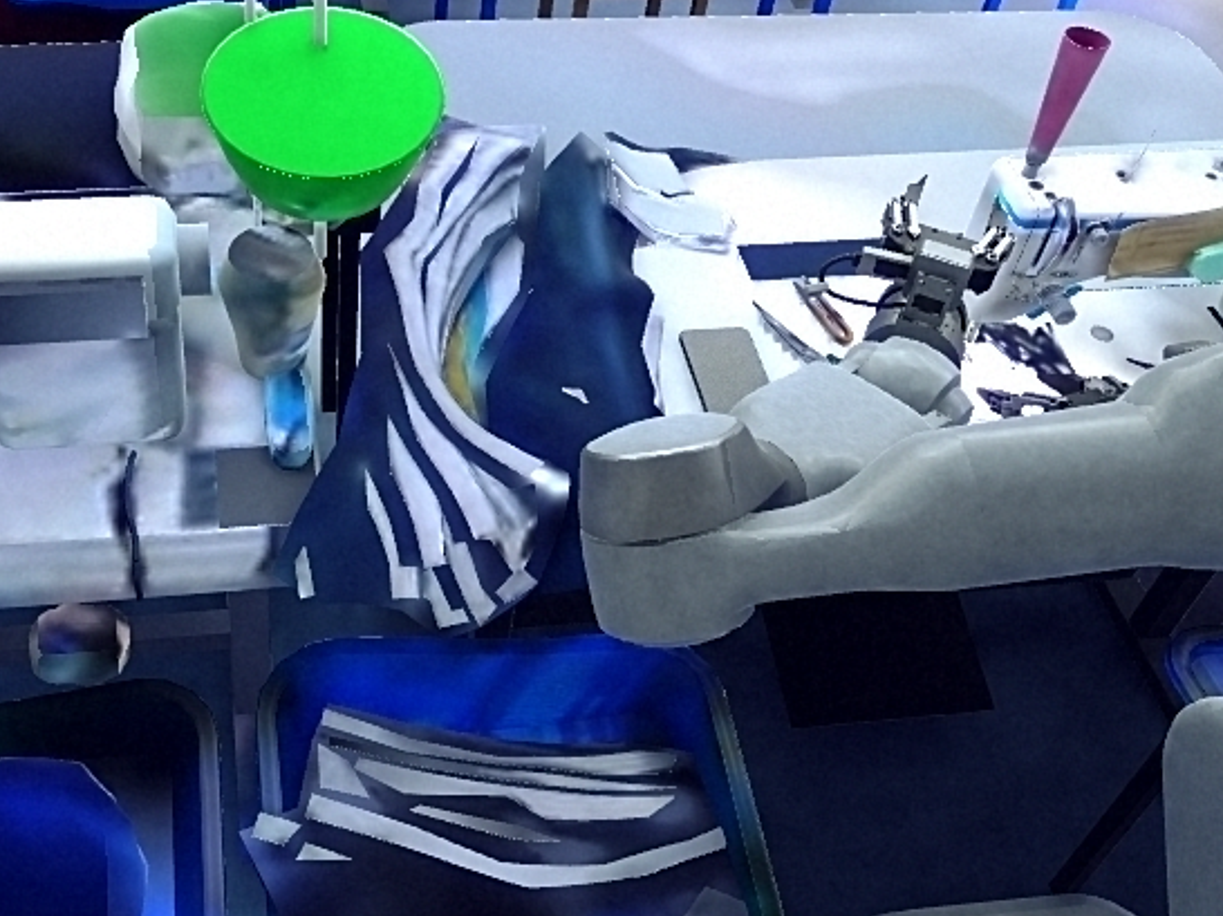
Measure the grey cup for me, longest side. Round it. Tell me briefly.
It's about 15 centimeters long.
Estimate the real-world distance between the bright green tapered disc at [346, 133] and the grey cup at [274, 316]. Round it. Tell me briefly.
~18 centimeters
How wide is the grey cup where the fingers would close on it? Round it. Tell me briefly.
The grey cup: about 10 centimeters.
